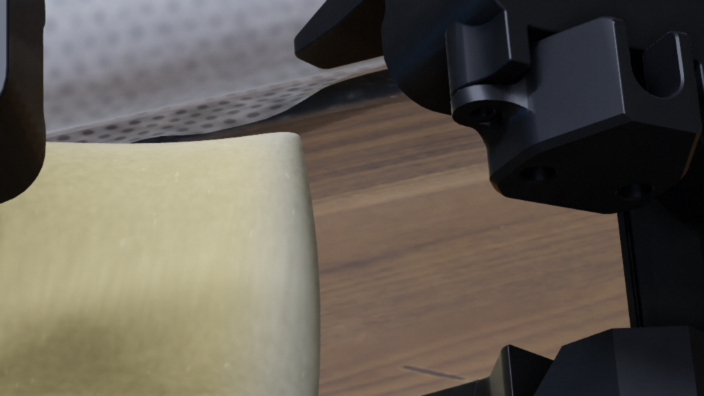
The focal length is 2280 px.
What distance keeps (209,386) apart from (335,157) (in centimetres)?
42.3

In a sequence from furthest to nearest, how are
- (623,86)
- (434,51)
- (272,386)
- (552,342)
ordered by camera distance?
(552,342) → (272,386) → (434,51) → (623,86)

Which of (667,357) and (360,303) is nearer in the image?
(667,357)

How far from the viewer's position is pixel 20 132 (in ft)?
1.235

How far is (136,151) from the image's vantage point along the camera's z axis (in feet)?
1.650

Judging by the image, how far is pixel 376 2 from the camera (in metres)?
0.475

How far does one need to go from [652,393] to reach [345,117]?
0.560 meters

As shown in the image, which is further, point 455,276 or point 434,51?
point 455,276

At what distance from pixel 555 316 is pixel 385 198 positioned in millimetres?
102

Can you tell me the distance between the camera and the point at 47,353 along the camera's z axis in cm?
47.9

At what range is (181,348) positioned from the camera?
483 mm

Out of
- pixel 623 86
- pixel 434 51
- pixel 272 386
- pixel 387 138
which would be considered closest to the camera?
pixel 623 86

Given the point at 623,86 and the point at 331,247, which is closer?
the point at 623,86

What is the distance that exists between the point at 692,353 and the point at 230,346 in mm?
136

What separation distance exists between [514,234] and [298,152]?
34.1cm

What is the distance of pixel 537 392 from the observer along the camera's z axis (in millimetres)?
385

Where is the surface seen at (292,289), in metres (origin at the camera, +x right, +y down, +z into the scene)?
(-0.013, 0.020, 0.496)

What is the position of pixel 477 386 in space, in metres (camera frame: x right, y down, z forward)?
(0.023, 0.035, 0.417)

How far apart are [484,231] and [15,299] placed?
38.6 cm

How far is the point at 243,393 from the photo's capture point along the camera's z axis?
0.482 m

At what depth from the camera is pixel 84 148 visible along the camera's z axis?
0.502 m

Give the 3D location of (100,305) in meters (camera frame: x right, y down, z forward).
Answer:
(-0.054, 0.023, 0.485)

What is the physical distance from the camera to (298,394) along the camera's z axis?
48.9 cm
